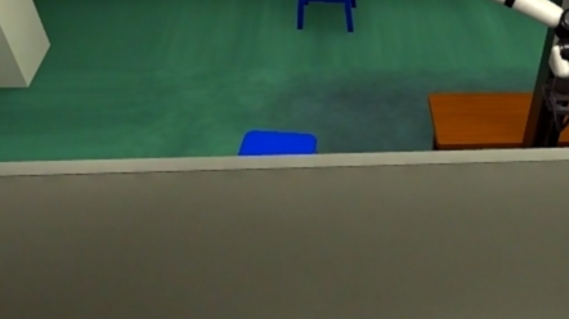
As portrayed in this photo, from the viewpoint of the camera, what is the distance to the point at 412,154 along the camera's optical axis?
1240 millimetres

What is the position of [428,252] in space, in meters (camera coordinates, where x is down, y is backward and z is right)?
(0.157, -1.048, 0.240)

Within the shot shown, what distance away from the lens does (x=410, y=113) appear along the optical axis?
10.739 feet

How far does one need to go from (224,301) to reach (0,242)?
1.287ft

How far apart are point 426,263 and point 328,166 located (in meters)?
0.295

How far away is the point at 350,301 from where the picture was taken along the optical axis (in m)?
0.988

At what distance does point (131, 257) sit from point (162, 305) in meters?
0.118

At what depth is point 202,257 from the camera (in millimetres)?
1088

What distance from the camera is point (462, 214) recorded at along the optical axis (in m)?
1.109

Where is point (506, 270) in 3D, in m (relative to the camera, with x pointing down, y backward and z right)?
(0.183, -1.001, 0.365)

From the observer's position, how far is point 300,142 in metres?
2.441

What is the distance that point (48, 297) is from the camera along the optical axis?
3.465 feet

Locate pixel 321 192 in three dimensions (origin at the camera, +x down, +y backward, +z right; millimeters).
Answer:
(61, -1183, 69)

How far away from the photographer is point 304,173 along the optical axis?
1227 millimetres

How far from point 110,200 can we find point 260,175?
0.259m

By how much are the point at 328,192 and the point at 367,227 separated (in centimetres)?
11.3

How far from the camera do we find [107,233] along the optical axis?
1.150 meters
